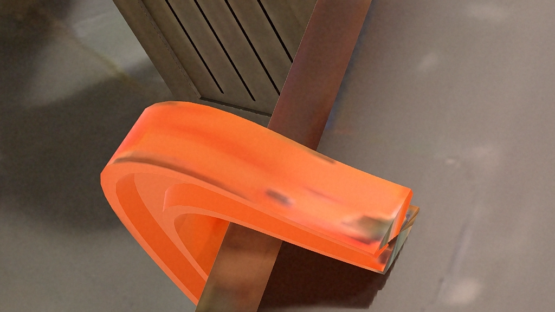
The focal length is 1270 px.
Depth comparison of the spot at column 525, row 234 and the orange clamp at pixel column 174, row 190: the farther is the orange clamp at pixel column 174, row 190.
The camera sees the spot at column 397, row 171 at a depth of three hundred forty-eight millimetres.
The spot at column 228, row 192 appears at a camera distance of three hundred thirty-eight millimetres.
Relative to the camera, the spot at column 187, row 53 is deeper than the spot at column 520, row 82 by one thousand two hundred seventeen millimetres.
